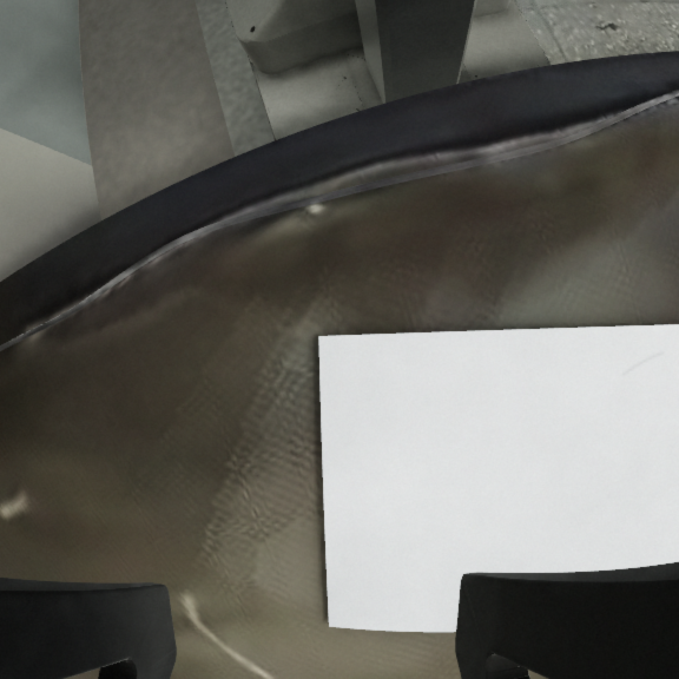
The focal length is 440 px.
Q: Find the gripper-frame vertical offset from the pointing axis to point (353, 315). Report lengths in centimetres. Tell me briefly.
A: Go 5.3 centimetres up.
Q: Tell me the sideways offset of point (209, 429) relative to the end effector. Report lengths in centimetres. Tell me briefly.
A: 2.9 centimetres to the left or so.
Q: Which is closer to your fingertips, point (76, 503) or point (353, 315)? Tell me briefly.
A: Point (353, 315) is the nearer one.
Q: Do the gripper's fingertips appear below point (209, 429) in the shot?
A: Yes.
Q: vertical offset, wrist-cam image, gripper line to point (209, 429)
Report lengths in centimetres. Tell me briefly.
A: I'd say 2.5 centimetres up.
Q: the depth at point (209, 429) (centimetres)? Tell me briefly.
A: Somewhere near 10.8 centimetres.
